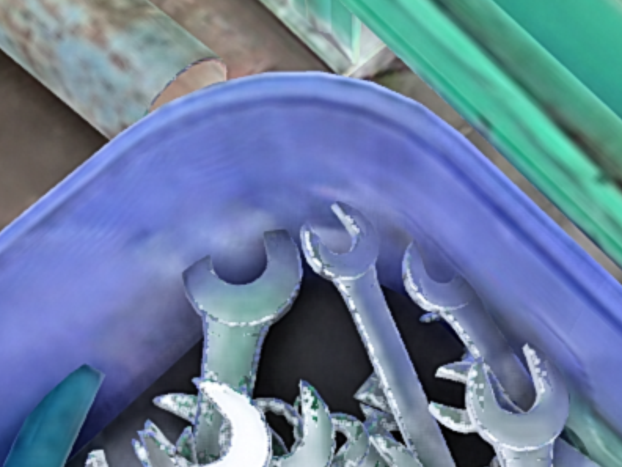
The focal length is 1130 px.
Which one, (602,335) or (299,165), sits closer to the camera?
(602,335)

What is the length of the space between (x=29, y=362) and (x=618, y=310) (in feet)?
0.57

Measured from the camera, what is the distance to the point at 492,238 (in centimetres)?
30.4

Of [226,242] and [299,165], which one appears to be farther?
[226,242]

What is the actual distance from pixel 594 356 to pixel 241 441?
0.324 feet

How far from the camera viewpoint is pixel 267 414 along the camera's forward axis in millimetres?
363

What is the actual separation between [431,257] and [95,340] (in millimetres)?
108

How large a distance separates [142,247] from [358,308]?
68 millimetres

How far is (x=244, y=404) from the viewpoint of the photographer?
0.31 meters

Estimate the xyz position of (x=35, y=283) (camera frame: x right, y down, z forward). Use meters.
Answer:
(-0.077, 0.014, 0.319)

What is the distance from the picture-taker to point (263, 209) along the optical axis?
35.7 cm

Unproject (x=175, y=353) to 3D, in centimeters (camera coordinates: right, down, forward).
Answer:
(-4.6, 4.0, 38.3)

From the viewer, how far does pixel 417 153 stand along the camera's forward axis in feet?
1.00

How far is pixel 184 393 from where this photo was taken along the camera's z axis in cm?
36.9

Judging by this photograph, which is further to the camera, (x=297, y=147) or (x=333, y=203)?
(x=333, y=203)

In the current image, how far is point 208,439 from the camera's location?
0.34 metres

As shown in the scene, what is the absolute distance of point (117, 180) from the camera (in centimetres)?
31.2
